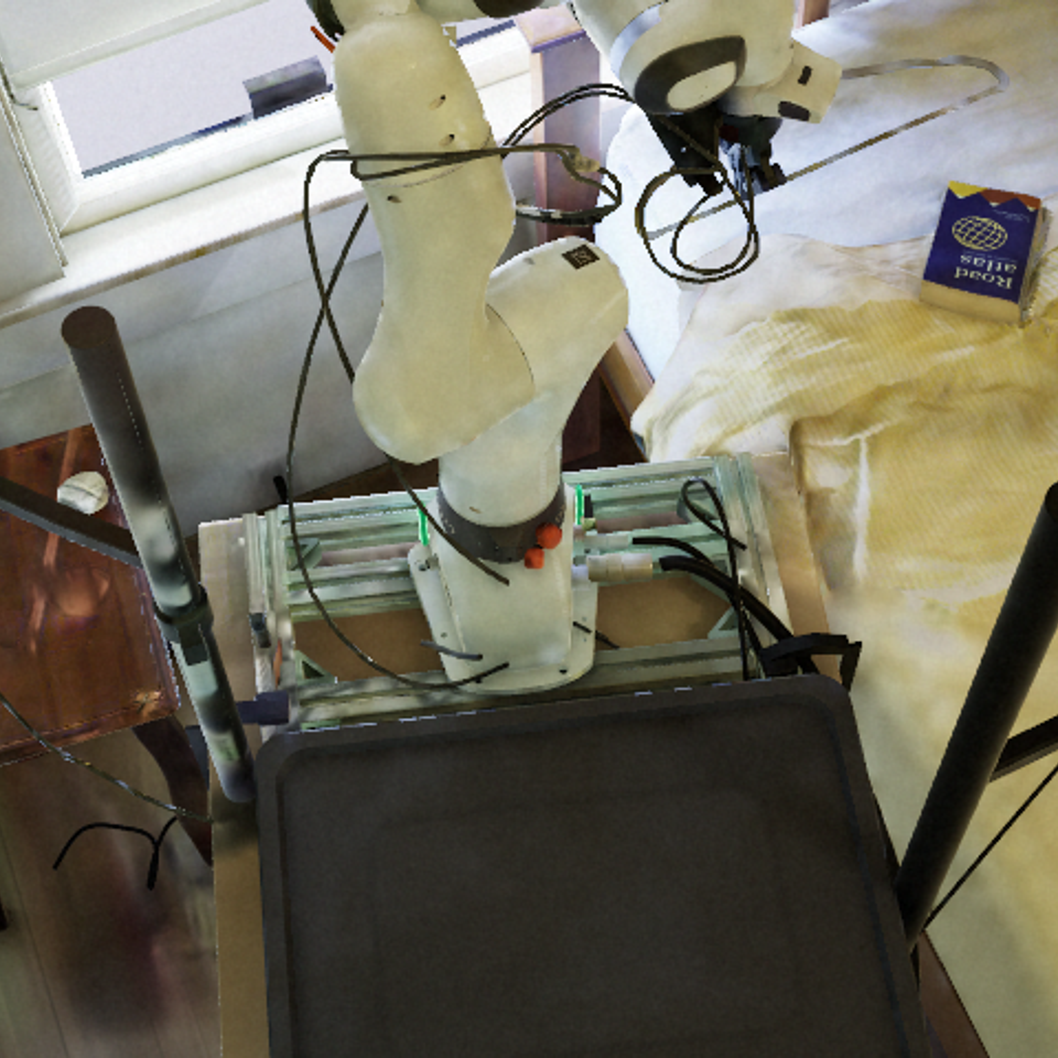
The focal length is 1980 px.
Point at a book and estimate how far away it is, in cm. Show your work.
Position in the image: (979, 263)
Endpoints: (932, 241), (1033, 263)
Apparent span = √((1033 − 932)² + (263 − 241)²) = 103 px
Real span ≈ 10.6 cm
Depth = focal length × real span / apparent span = 1980 × 10.6 / 103 = 203.8 cm
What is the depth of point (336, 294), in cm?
260.7
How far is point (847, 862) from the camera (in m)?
1.612
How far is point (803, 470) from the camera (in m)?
1.988
